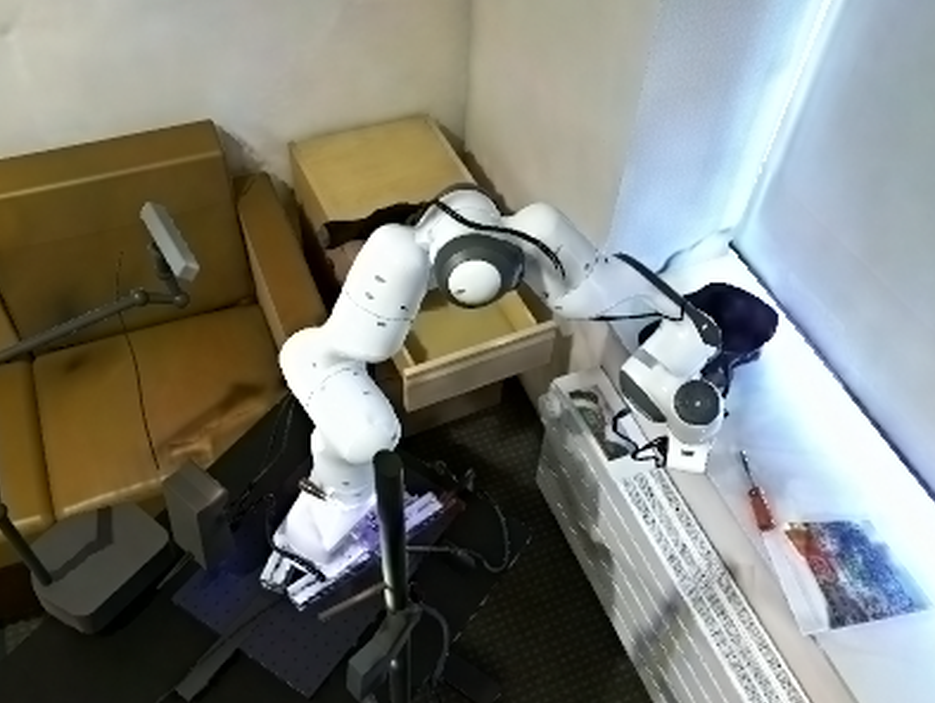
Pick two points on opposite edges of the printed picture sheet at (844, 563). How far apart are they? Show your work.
Actual span ≈ 20.8 cm
Opposite edges: (836, 520), (857, 624)
Apparent span = √((857 − 836)² + (624 − 520)²) = 106 px
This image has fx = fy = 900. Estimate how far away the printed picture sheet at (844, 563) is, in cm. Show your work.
Depth = focal length × actual span ÷ apparent span = 900 × 20.8 ÷ 106 = 176.6 cm
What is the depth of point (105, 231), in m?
2.150
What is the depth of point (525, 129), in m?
2.190
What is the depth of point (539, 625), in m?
2.408
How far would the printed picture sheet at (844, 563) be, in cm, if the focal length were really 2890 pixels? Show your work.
Depth = focal length × actual span ÷ apparent span = 2890 × 20.8 ÷ 106 = 567.1 cm
